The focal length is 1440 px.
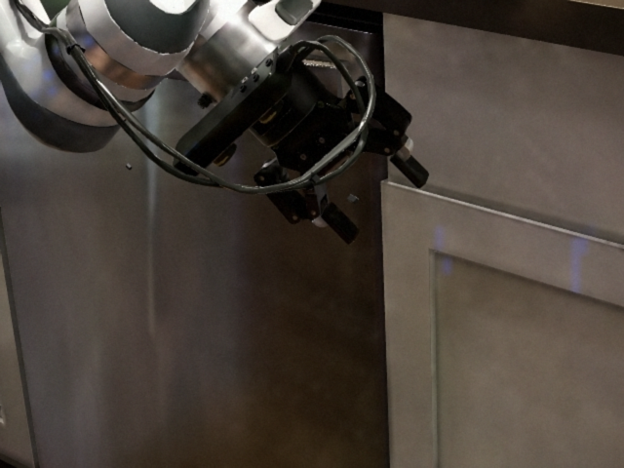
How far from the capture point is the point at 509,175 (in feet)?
4.185

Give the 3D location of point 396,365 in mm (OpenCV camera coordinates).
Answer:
(85, 132, 1450)

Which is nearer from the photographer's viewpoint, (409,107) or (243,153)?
(409,107)

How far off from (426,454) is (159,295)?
384mm

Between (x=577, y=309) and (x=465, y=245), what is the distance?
0.121m

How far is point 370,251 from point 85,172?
1.372 feet

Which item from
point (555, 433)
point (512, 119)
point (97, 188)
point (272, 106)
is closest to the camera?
point (272, 106)

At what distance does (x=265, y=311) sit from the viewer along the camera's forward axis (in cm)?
155.1

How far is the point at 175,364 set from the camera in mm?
1687

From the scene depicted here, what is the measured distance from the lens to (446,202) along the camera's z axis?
1328mm

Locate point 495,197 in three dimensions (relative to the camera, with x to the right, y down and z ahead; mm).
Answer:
(166, -33, 1295)

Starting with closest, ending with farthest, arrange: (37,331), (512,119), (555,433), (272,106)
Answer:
(272,106), (512,119), (555,433), (37,331)

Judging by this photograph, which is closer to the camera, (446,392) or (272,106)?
(272,106)

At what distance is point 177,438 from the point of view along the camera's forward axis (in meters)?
1.737

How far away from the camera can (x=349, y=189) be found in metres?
1.407

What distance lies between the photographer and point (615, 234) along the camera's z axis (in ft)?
4.019

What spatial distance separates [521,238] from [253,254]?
351 millimetres

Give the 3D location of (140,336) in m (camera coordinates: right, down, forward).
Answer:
(-0.204, 0.123, 1.712)

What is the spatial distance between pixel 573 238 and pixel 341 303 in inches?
11.99

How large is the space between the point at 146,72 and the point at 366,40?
0.275 meters

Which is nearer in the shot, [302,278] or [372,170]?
[372,170]

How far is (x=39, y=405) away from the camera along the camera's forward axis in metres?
1.912

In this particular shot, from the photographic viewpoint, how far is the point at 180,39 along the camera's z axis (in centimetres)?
112.0
